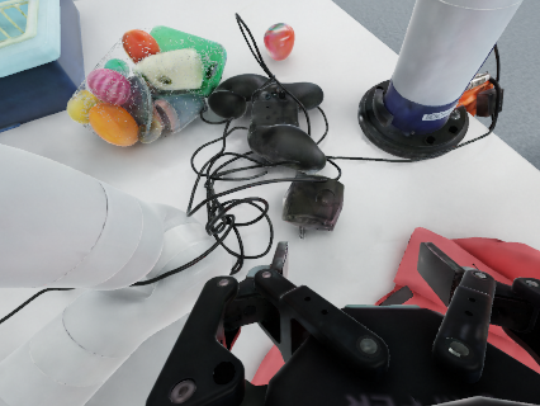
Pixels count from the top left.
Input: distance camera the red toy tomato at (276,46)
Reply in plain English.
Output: Roughly 42 centimeters from the viewpoint.
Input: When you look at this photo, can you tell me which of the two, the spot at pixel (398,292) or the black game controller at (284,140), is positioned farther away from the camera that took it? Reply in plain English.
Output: The black game controller at (284,140) is further away.
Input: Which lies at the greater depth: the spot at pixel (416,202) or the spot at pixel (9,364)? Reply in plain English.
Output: The more distant is the spot at pixel (416,202).
